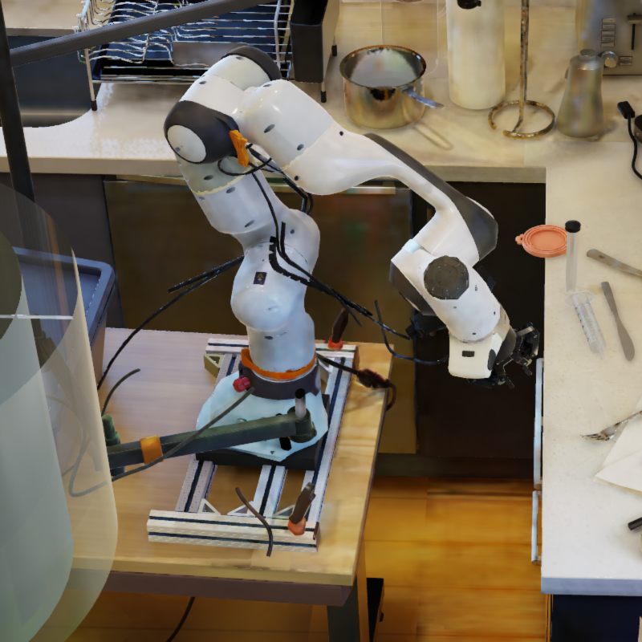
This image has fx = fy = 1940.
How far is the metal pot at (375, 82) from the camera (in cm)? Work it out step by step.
True size ≈ 17.7 cm
Edge pixels: (345, 103), (426, 68)
Size in pixels = √((426 - 345)² + (103 - 68)²) = 88 px
Depth = focal length × true size / size in pixels = 1940 × 17.7 / 88 = 390.2 cm
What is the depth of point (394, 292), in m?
4.004
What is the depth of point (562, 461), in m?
3.121
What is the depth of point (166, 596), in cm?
413.1
